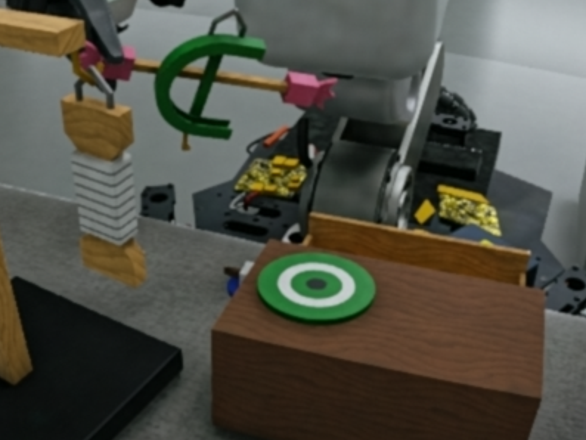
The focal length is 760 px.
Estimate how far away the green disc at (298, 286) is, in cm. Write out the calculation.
True size ≈ 5.6 cm
Opposite edges: (257, 282), (374, 295)
Apparent size = √((374 − 257)² + (295 − 282)²) = 118 px
Depth = focal length × true size ÷ apparent size = 760 × 5.6 ÷ 118 = 36.1 cm
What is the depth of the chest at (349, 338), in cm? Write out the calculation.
True size ≈ 14.5 cm
Opposite edges: (221, 313), (543, 377)
Apparent size = √((543 − 221)² + (377 − 313)²) = 328 px
Depth = focal length × true size ÷ apparent size = 760 × 14.5 ÷ 328 = 33.6 cm
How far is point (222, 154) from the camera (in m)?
1.399
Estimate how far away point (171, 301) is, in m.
0.460
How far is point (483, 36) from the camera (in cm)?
195.5
